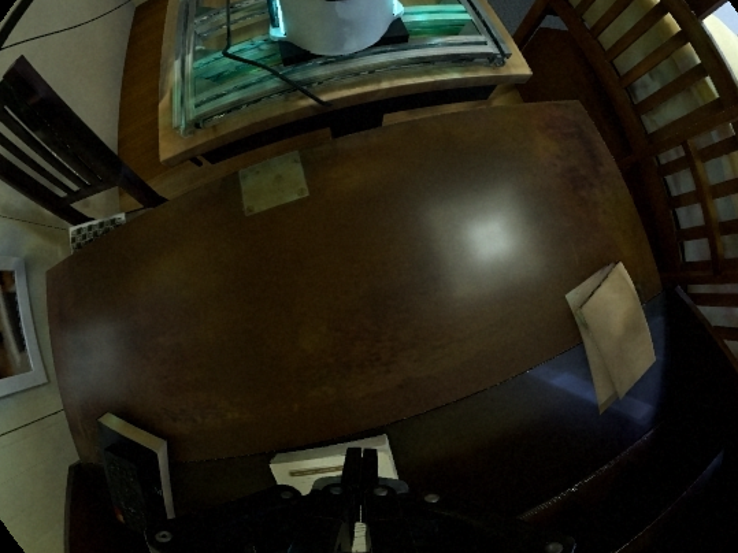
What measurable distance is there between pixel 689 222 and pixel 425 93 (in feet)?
2.94

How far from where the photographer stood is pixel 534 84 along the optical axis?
103.1 cm

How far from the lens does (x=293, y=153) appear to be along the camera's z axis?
1.136ft

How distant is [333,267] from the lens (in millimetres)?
324

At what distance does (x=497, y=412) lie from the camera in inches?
11.85

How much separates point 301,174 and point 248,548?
0.35 metres

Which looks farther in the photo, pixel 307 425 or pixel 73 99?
pixel 73 99

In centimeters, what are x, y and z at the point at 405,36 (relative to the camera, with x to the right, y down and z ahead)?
(4.8, -31.7, 31.8)

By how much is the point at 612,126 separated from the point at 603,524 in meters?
1.24

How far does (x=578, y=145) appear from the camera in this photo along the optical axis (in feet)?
1.15

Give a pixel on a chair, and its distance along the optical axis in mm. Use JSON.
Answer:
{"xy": [82, 141], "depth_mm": 362}

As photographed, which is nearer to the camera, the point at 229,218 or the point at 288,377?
the point at 288,377

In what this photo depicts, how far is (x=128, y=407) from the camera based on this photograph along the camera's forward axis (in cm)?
29.7

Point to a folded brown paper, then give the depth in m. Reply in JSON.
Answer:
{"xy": [601, 322], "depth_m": 0.299}

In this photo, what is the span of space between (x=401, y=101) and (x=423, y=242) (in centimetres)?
26.2

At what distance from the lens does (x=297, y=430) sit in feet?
0.97

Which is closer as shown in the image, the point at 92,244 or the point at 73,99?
the point at 92,244

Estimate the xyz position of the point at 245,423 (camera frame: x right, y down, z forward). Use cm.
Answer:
(-13.7, 16.4, 29.7)

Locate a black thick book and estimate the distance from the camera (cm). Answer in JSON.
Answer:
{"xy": [121, 434], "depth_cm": 25.6}

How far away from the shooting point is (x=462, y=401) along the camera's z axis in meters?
0.30
